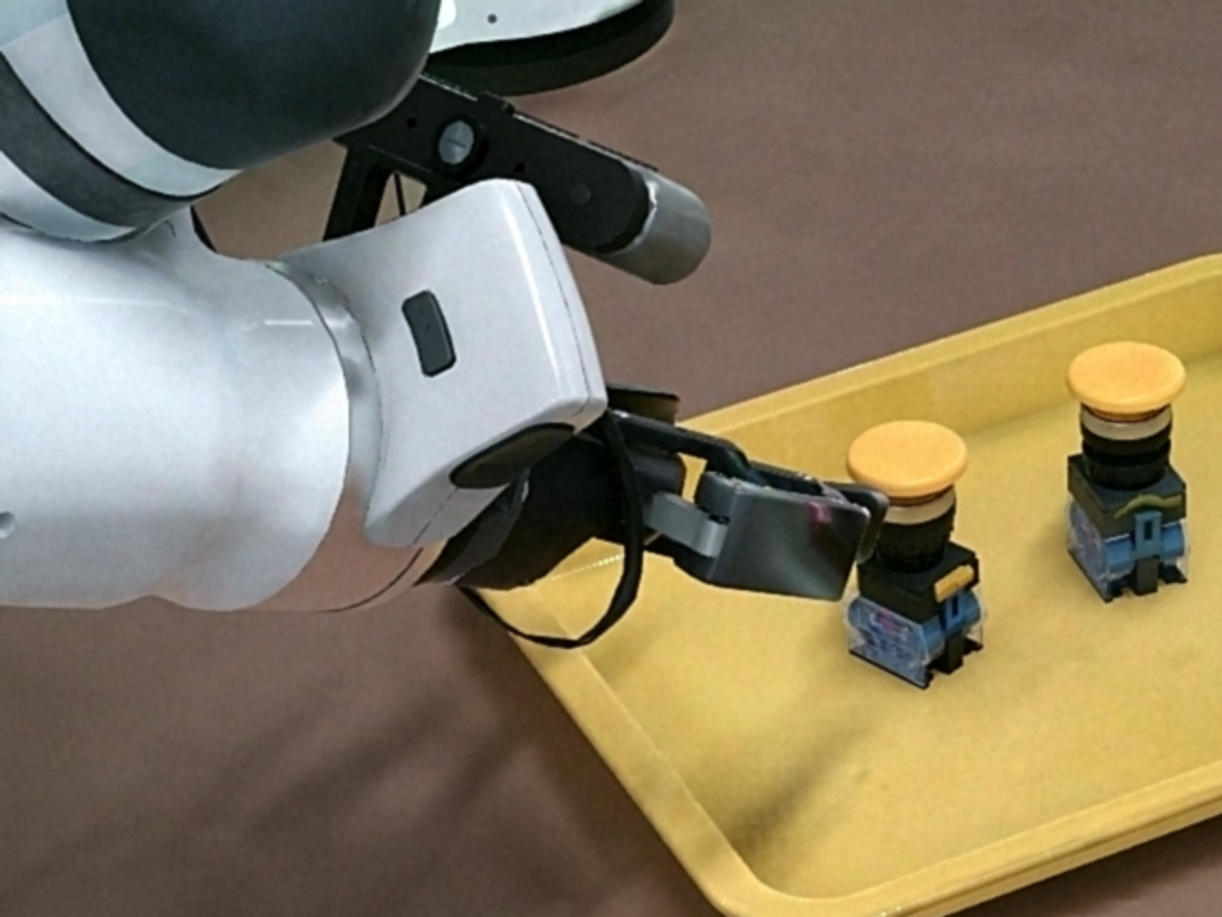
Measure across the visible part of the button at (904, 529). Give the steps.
True size ≈ 8.7 cm
Opposite edges: (892, 422), (923, 690)
Size in the image = √((923 − 892)² + (690 − 422)²) = 270 px
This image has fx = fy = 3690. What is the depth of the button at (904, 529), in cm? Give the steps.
Depth = focal length × true size ÷ size in the image = 3690 × 8.7 ÷ 270 = 118.9 cm
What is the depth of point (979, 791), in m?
1.139
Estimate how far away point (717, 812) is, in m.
1.140
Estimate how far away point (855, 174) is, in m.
1.453
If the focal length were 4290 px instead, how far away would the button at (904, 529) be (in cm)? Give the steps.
Depth = focal length × true size ÷ size in the image = 4290 × 8.7 ÷ 270 = 138.2 cm
